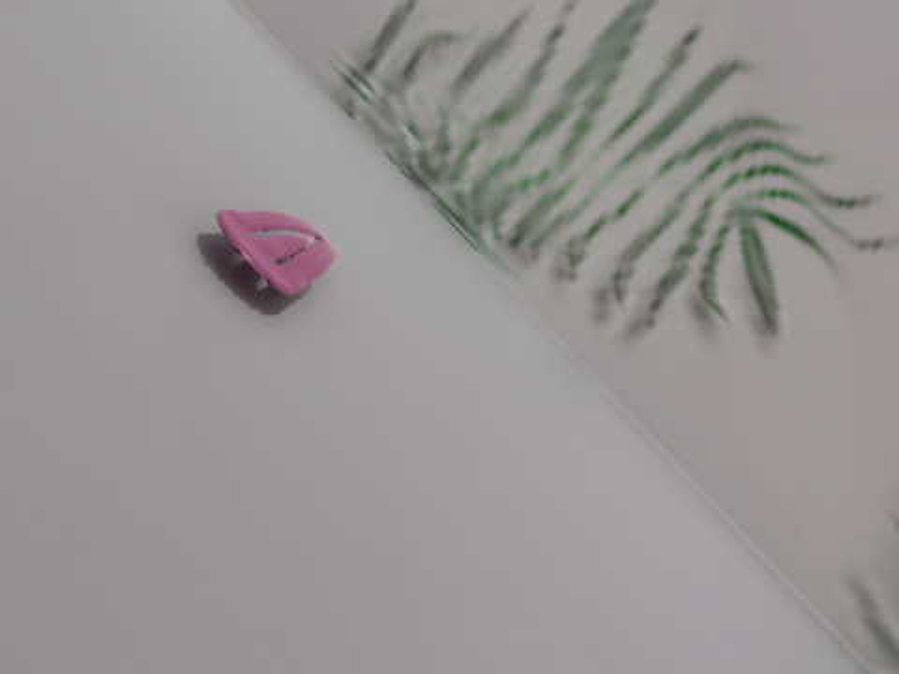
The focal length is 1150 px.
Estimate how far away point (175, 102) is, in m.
0.174
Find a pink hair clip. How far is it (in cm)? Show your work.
Pixel: (323, 257)
Edge pixels: (246, 211), (314, 279)
Size in the image = sqrt((314 - 246)^2 + (279 - 211)^2) = 96 px
Actual size: about 1.2 cm
Depth = focal length * actual size / size in the image = 1150 * 1.2 / 96 = 14.4 cm
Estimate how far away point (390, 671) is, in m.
0.091
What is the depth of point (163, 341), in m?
0.104
